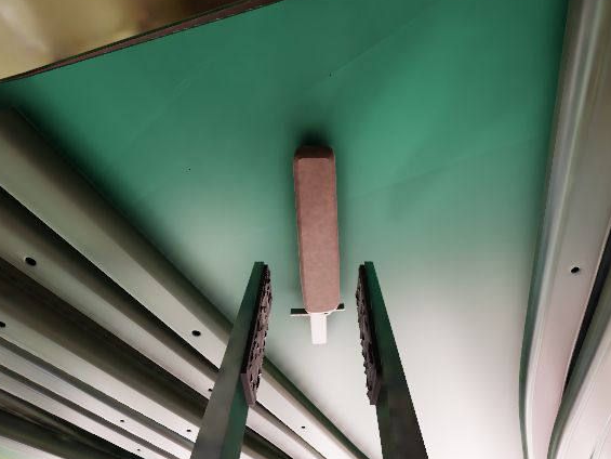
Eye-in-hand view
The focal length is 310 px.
Question: Would you say point (x=470, y=337) sits under 0.1 m away from the camera? Return a boolean.
Answer: false

Question: distance from camera to the grey metal bar @ (x=68, y=195)?
Answer: 0.142 m

Question: Give the depth of point (x=600, y=194) relative to the camera.
Answer: 0.128 m

Question: How far from point (x=600, y=194) is the grey metal bar @ (x=68, y=195)?
Answer: 0.230 m

Question: Which one's nearer, point (x=268, y=70) or point (x=428, y=351)?
Answer: point (x=268, y=70)

Question: How far does point (x=347, y=407) lie from the point of view of this shot?
Answer: 0.280 m

Question: Camera-wise, point (x=70, y=133) or point (x=305, y=13), which is closer?
Answer: point (x=305, y=13)

